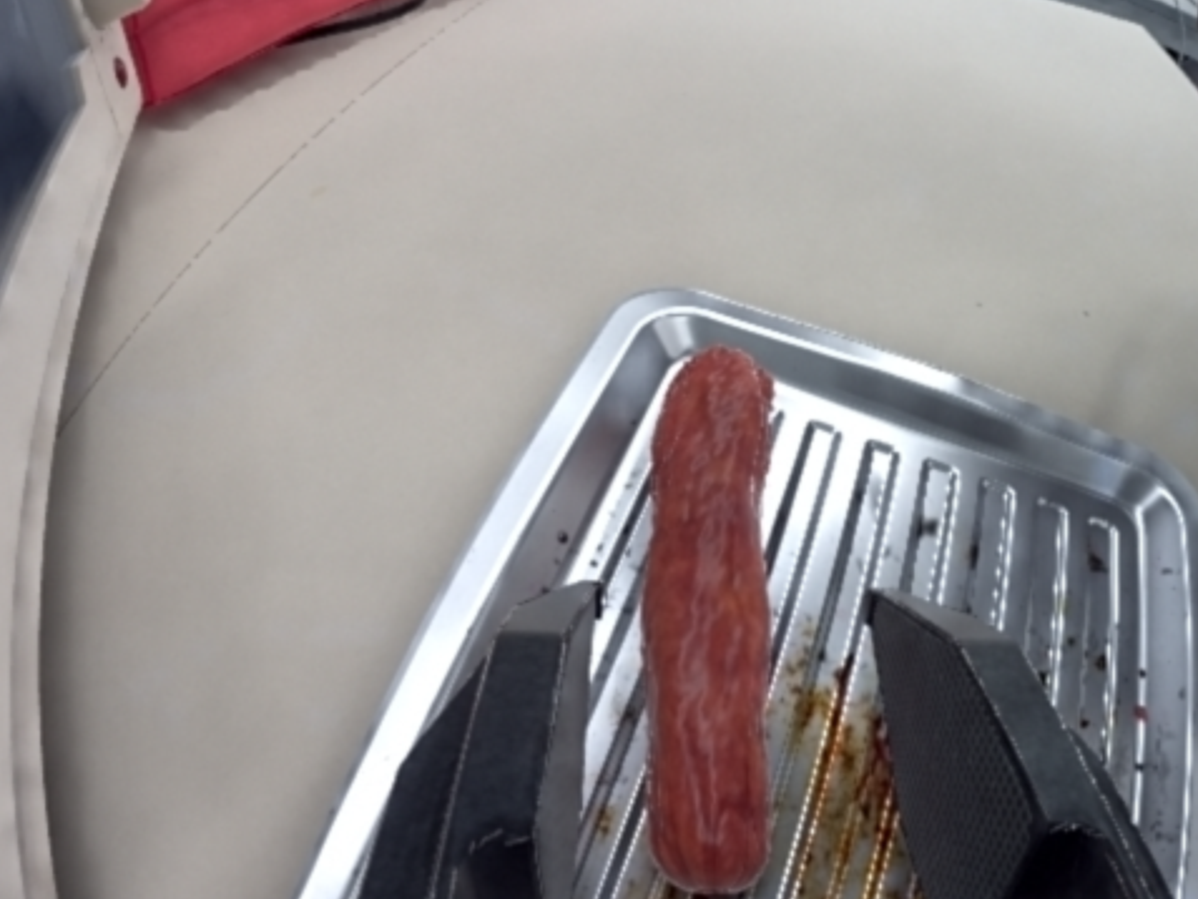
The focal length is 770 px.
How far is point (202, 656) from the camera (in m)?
0.115
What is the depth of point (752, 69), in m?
0.252
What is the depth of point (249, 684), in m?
0.114
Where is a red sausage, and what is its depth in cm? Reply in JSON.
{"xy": [709, 734], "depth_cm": 9.8}
